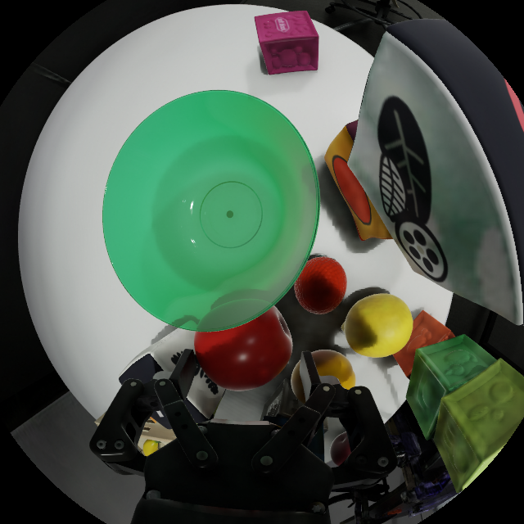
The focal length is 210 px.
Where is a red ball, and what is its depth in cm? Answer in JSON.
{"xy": [315, 291], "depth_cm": 13.8}
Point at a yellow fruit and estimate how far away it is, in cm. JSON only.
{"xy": [368, 333], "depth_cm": 13.3}
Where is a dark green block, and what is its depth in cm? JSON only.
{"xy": [425, 383], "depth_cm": 10.2}
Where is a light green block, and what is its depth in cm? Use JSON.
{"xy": [449, 408], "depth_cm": 6.0}
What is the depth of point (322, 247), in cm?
17.9
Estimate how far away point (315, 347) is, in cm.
19.3
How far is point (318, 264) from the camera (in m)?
0.150
